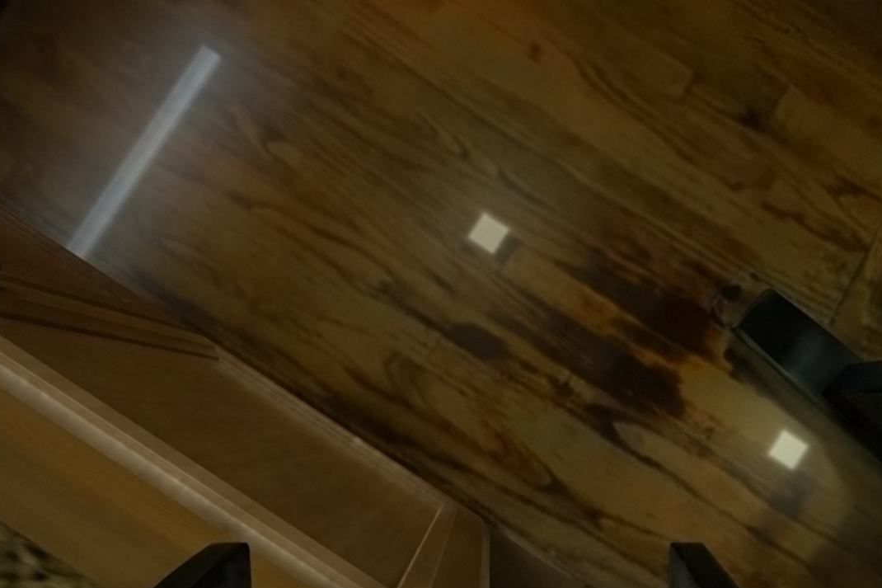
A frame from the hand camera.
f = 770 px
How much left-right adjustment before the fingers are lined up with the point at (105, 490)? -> 162 millimeters to the left
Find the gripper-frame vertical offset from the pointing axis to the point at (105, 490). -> 21 millimeters down
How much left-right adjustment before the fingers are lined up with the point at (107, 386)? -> 255 millimeters to the left
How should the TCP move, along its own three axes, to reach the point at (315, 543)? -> 98 millimeters to the left, 74 millimeters down, 253 millimeters forward
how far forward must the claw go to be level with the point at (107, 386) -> 341 millimeters
